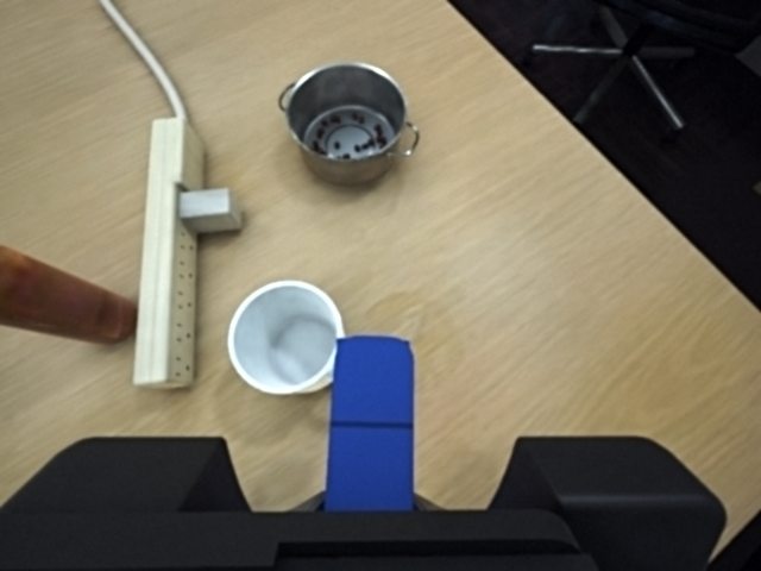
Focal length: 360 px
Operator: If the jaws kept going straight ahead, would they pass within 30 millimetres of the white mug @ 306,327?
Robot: no
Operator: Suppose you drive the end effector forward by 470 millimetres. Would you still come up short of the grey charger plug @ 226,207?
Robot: no
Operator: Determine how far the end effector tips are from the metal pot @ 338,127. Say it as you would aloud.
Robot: three hundred eighty-three millimetres
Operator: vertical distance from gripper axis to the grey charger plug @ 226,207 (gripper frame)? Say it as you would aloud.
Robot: up eighty-four millimetres
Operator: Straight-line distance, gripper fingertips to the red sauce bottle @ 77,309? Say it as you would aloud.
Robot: two hundred sixty-four millimetres
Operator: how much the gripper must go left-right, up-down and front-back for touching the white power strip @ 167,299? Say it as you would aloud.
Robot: left one hundred sixty-seven millimetres / up sixteen millimetres / forward one hundred eighty millimetres
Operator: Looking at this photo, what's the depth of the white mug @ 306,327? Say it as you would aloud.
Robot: three hundred thirty-seven millimetres
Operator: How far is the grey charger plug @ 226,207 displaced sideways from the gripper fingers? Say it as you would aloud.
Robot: left one hundred thirty millimetres
